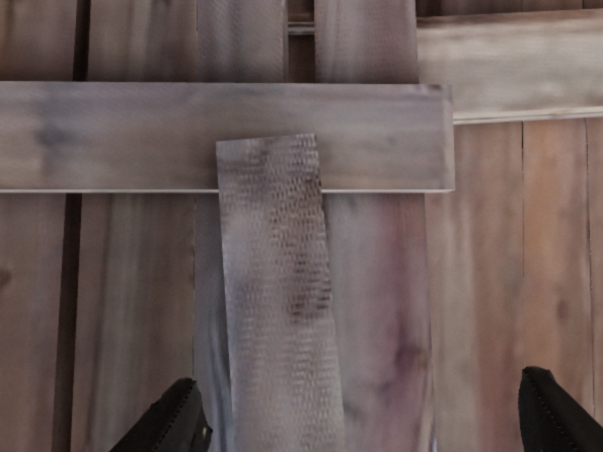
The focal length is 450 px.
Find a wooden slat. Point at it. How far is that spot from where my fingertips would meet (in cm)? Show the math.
Where the fingertips would meet: pixel (360, 392), depth ≈ 9.6 cm
Wooden slat: pixel (274, 424), depth ≈ 16.6 cm
Ahead = object depth − fingertip depth = 16.6 − 9.6 = 7.0 cm
Right of the fingertips ≈ -3.1 cm
Down from the fingertips ≈ 4.6 cm
Straight-line distance = √(ahead² + right² + down²) = √(7.0² + (-3.1)² + 4.6²) = 8.9 cm
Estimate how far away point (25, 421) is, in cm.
21.3
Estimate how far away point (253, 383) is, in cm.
16.7
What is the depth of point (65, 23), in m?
0.24
